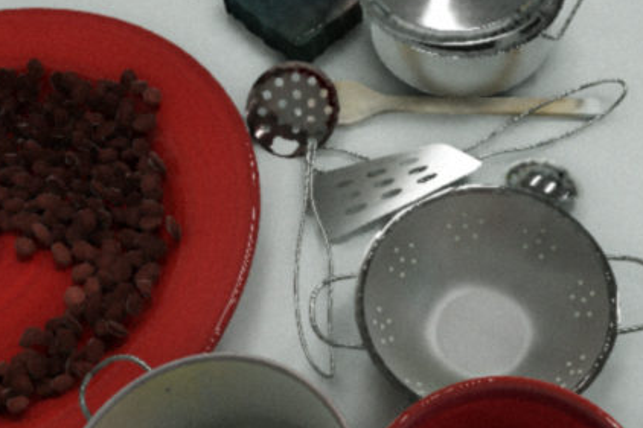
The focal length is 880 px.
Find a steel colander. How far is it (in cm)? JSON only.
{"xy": [486, 242], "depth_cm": 36.4}
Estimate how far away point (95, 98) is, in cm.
41.5
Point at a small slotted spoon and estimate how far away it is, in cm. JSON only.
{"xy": [252, 118], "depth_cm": 42.1}
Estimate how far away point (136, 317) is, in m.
0.363
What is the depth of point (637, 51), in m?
0.442
